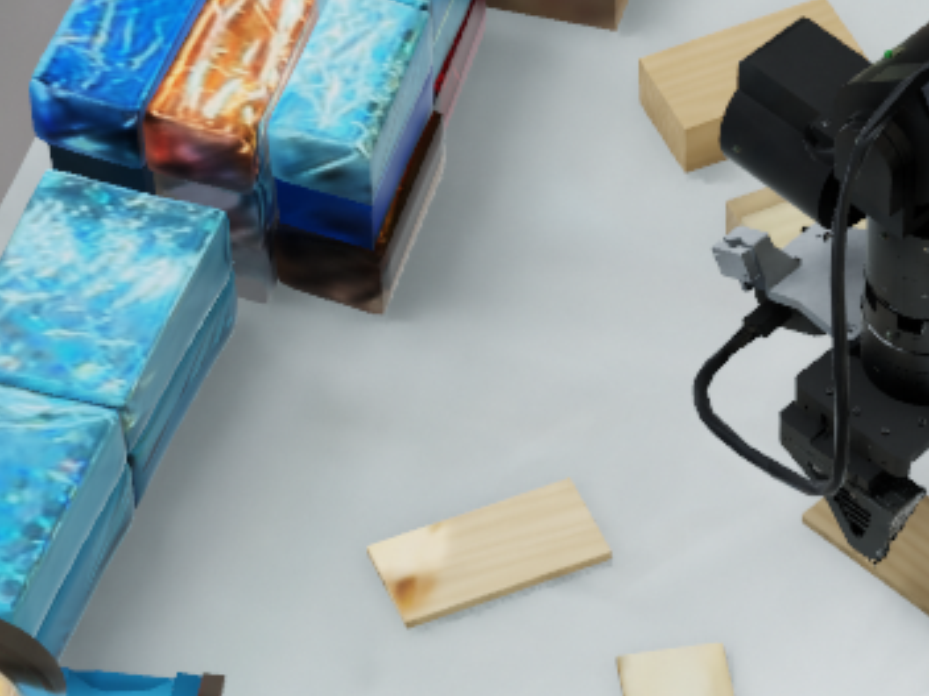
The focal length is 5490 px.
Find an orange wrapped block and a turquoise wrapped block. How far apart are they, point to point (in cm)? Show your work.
Orange wrapped block: pixel (209, 117), depth ≈ 245.9 cm
Turquoise wrapped block: pixel (114, 251), depth ≈ 244.6 cm
Gap across the image ≈ 7.4 cm
Depth gap = 245.9 − 244.6 = 1.3 cm
Straight-line distance = √(gap across the image² + depth gap²) = √(7.4² + 1.3²) = 7.5 cm
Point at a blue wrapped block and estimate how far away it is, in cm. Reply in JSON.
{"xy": [130, 38], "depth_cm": 249.2}
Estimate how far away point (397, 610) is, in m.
2.409
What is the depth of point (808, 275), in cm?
235.2
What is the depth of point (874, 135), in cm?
215.0
